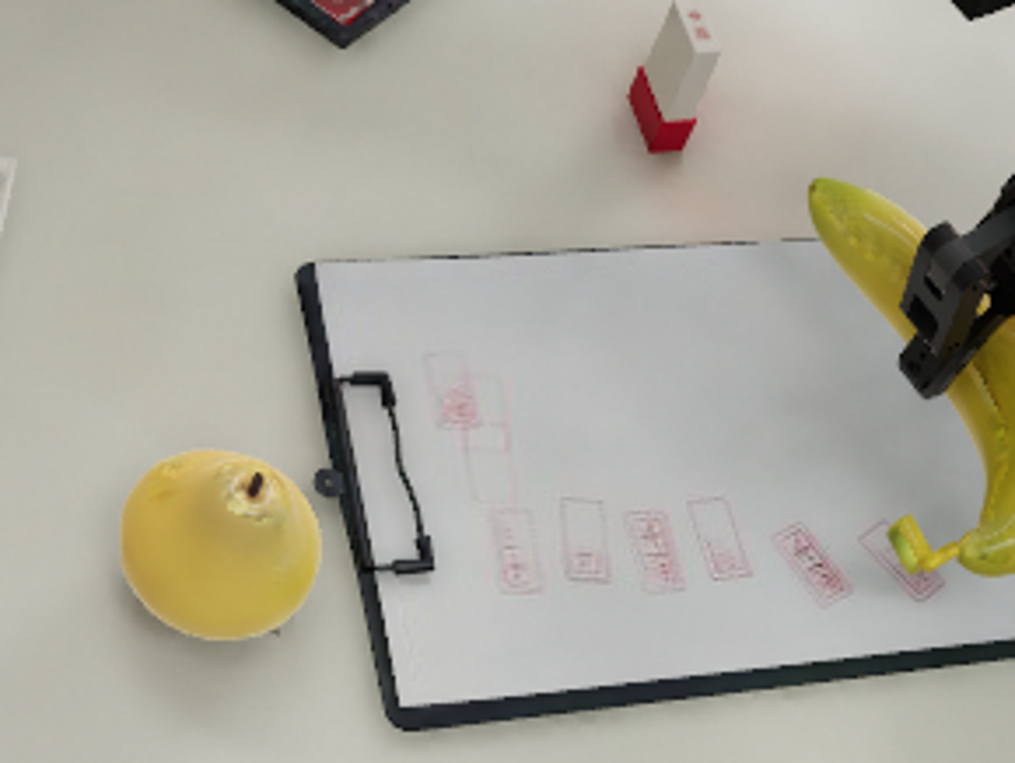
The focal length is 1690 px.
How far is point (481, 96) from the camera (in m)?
0.810
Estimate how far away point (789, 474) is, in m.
0.733
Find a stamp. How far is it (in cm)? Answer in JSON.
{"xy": [659, 85], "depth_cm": 79.4}
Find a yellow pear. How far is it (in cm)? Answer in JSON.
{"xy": [232, 526], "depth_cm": 58.8}
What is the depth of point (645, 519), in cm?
70.9
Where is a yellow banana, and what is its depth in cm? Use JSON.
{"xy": [1013, 435], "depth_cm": 63.7}
